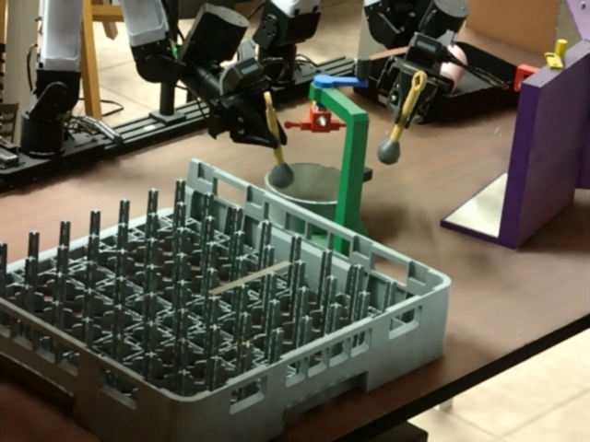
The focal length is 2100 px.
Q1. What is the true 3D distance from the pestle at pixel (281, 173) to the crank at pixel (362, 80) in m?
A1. 0.17 m

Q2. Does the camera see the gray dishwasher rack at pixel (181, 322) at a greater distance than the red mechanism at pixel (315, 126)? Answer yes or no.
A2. no

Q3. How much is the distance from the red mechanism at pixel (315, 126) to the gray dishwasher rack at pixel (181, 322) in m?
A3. 0.50 m

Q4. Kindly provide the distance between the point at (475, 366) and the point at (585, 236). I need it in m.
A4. 0.46 m

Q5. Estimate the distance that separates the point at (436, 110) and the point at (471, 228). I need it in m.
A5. 0.18 m

